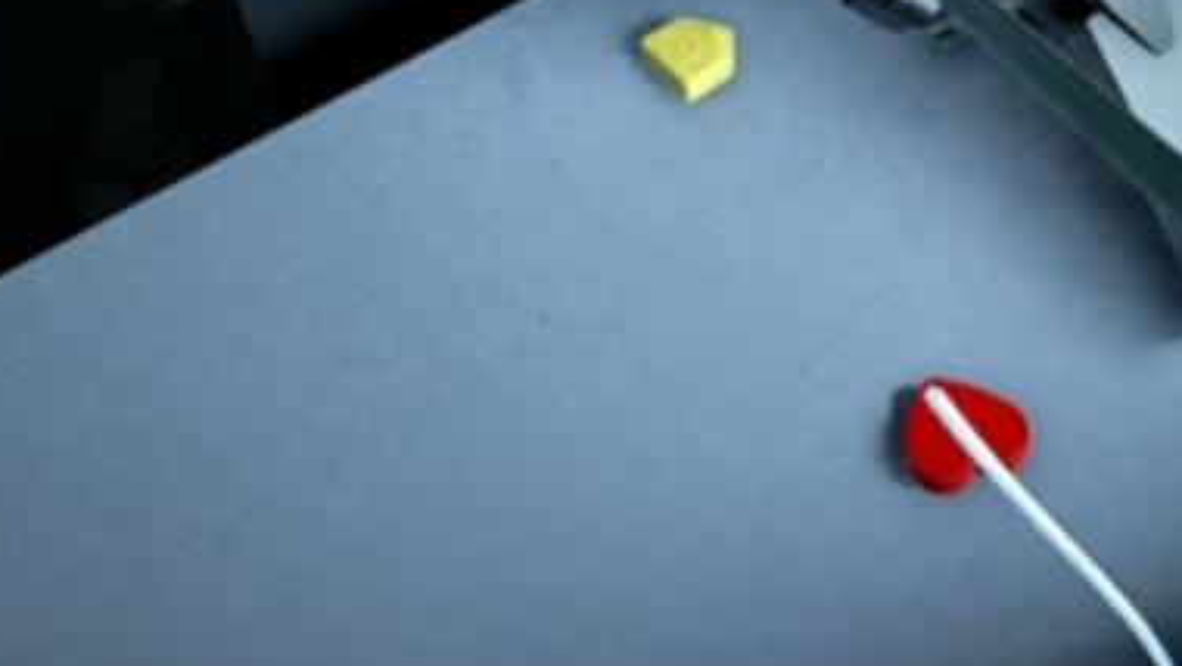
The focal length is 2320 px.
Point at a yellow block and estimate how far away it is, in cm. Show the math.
Position in the image: (704, 66)
Opposite edges: (659, 75), (730, 28)
Size in pixels = √((730 − 659)² + (75 − 28)²) = 85 px
Physical size ≈ 4.5 cm
Depth = focal length × physical size ÷ size in pixels = 2320 × 4.5 ÷ 85 = 122.8 cm
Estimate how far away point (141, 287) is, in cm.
125.2
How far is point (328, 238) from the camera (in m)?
1.25
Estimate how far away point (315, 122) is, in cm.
129.3
